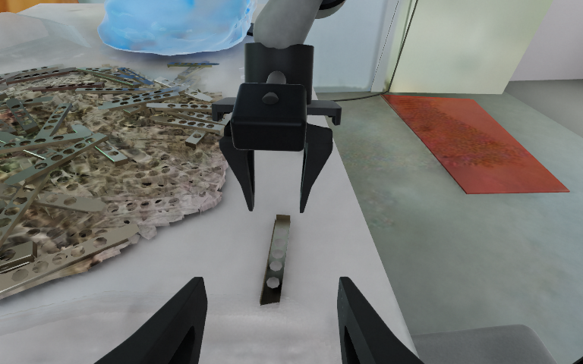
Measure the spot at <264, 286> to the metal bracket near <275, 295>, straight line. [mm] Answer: 14 mm
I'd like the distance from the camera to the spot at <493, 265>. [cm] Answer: 125.8 cm
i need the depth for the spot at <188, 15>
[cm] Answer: 64.8 cm
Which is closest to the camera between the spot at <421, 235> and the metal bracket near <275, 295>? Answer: the metal bracket near <275, 295>
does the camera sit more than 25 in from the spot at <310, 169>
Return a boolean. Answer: false
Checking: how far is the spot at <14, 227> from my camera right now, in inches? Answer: 12.6 in
